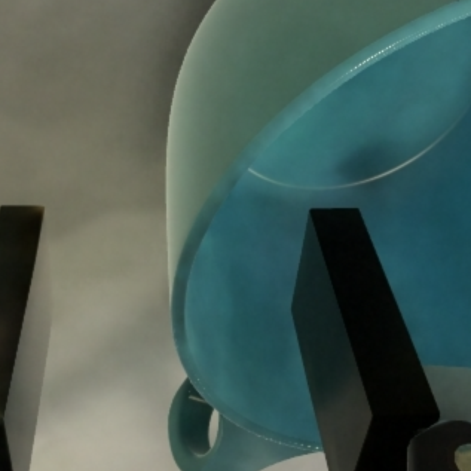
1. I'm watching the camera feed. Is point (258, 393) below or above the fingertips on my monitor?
Below.
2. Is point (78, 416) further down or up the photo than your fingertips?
Down.
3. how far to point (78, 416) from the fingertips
Roughly 5in.
